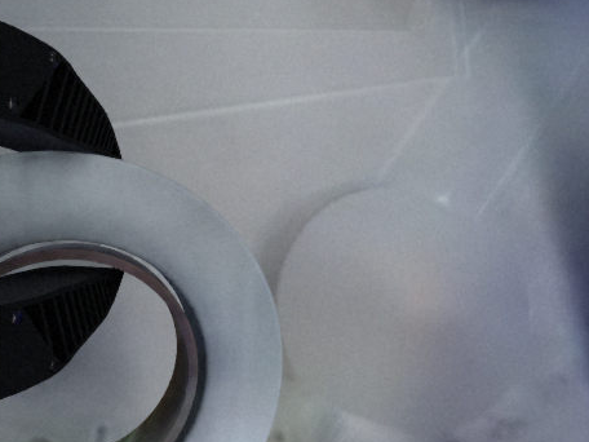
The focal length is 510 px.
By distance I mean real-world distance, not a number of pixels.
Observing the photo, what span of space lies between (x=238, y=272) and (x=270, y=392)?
4.5 centimetres

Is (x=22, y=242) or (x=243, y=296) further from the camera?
(x=243, y=296)

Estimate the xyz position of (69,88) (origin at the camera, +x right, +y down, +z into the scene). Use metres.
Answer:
(-0.064, -0.038, 0.146)

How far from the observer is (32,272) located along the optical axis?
0.537 ft

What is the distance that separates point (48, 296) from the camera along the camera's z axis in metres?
0.134

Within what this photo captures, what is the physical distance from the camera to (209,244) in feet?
0.566

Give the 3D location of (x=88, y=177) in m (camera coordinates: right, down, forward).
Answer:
(-0.064, -0.013, 0.159)

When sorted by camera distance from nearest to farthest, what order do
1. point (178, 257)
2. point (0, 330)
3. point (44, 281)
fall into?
point (0, 330) → point (44, 281) → point (178, 257)

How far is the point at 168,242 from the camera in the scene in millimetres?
168

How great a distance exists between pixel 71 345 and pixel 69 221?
0.038 m

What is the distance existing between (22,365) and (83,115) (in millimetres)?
74

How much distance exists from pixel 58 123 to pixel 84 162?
0.019m

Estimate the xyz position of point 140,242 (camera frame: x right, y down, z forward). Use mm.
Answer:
(-50, 7, 165)

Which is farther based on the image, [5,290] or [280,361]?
[280,361]

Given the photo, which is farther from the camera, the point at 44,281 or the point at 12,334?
the point at 44,281

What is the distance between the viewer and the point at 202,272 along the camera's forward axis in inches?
6.77

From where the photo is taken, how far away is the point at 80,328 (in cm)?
15.0

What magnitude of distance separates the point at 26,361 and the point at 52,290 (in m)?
0.020

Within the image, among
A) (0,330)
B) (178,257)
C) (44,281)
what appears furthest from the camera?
(178,257)

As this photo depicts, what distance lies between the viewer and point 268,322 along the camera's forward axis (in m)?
0.179

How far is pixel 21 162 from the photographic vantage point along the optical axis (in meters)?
0.152

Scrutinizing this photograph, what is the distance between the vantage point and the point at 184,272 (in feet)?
0.558

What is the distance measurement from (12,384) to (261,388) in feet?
0.271
